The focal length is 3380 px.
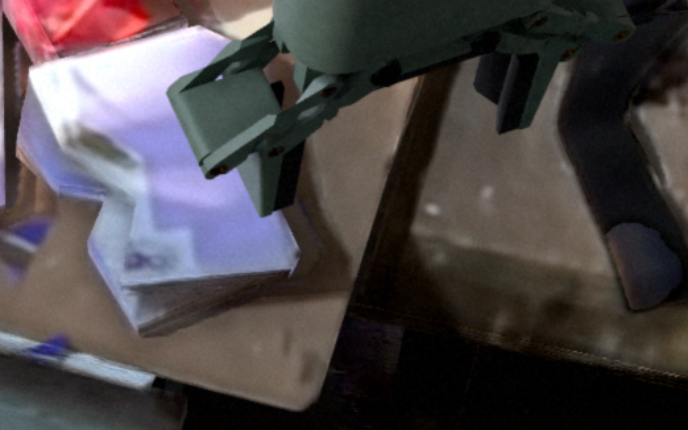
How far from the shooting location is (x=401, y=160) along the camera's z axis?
1.323m

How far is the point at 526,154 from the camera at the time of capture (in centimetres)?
132.9

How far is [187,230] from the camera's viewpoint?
4.092 feet

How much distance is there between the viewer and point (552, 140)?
1334 mm

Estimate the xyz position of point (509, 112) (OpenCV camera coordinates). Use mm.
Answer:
(56, -35, 1142)

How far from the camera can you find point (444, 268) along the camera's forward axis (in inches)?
51.13

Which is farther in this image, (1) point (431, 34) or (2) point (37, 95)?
(2) point (37, 95)

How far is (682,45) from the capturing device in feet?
4.475

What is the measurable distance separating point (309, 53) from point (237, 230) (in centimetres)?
22.3

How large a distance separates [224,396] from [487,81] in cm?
68.5

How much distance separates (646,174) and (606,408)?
15.77 inches

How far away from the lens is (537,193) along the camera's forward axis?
4.332ft

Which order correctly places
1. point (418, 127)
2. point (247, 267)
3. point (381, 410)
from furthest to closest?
point (381, 410) > point (418, 127) > point (247, 267)

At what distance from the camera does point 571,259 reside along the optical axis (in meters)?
1.306

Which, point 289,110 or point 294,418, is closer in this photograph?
point 289,110

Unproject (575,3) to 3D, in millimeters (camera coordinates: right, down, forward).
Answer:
(76, -69, 1110)

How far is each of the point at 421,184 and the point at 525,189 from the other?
0.041m
